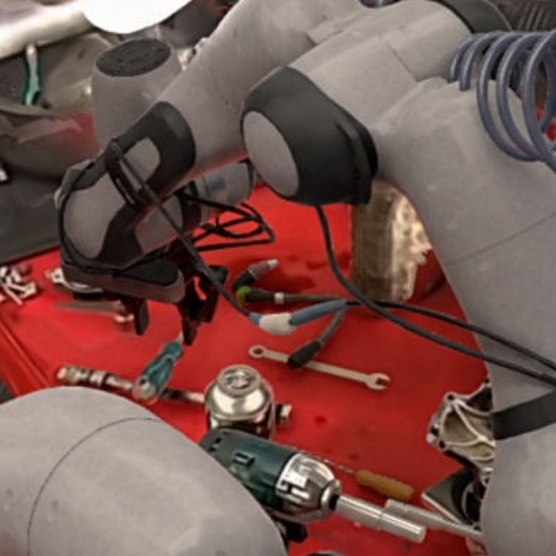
> Guess how far the green handled screwdriver at [161, 368] is from the lens. Report lengths in m.
2.29m
> Would you say the spot at [74, 149] lies more than 2m from where the camera is? (yes/no)
yes
> What's the depth of the spot at [245, 294] in this frame, in m?
2.42m
> Measure the straight-line distance from the spot at [74, 149] to the green handled screwdriver at [161, 368]. Report lengths in m.
0.41m
